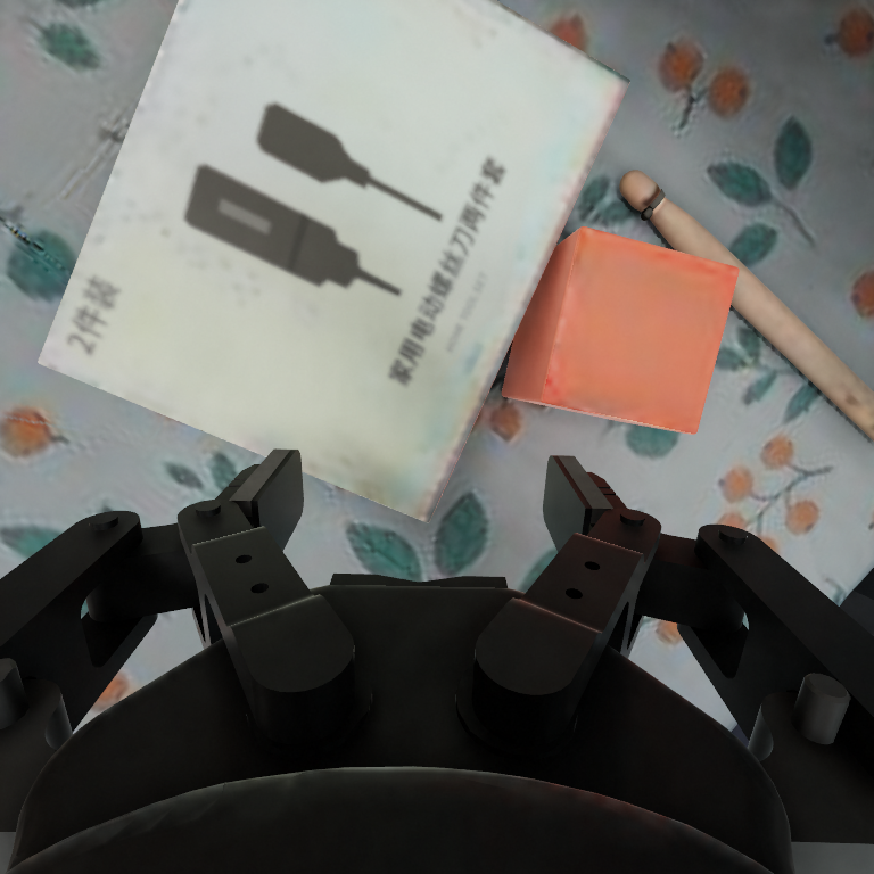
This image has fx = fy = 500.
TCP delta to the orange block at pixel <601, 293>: Right by 2.7 in; up by 2.1 in; forward by 2.3 in.
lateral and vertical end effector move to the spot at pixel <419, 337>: Left by 0.1 in; up by 1.4 in.
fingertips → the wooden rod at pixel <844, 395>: 10.0 in.
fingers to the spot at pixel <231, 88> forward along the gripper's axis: 3.0 in.
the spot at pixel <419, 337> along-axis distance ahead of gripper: 2.5 in.
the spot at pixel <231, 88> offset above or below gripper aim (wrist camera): Up by 4.9 in.
